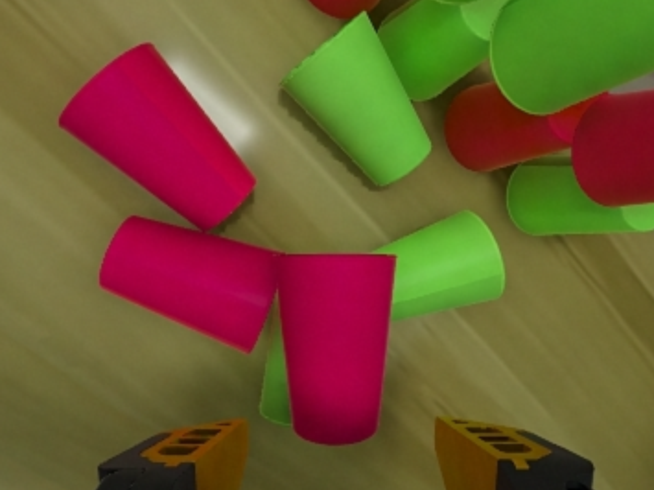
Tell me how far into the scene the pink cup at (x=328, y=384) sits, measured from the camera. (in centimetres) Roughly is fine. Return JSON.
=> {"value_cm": 18}
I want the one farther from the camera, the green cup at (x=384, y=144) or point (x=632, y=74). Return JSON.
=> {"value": "green cup at (x=384, y=144)"}
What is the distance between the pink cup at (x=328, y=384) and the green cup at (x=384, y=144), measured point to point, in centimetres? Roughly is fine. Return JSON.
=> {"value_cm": 13}
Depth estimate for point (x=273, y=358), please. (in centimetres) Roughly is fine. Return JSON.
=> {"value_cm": 24}
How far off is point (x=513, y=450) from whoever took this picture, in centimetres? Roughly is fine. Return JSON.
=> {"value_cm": 13}
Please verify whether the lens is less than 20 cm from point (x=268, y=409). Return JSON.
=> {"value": false}
